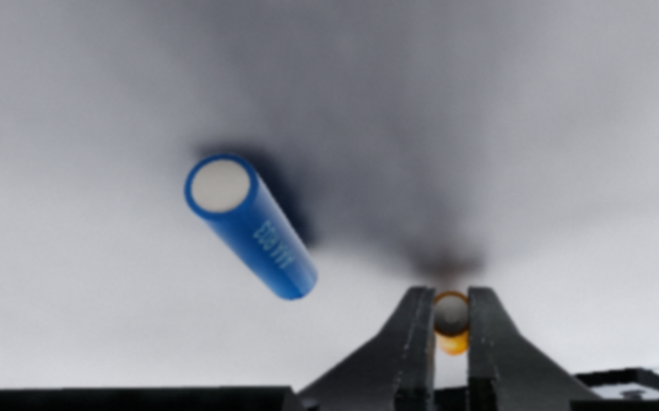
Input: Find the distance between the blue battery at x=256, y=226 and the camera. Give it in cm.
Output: 10.0 centimeters
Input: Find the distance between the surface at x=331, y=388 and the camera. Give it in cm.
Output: 8.8 centimeters
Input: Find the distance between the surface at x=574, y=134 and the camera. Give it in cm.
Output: 8.8 centimeters
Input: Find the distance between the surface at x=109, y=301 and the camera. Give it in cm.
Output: 18.0 centimeters
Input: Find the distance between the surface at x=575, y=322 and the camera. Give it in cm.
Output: 19.2 centimeters
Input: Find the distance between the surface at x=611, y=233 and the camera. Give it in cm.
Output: 12.1 centimeters
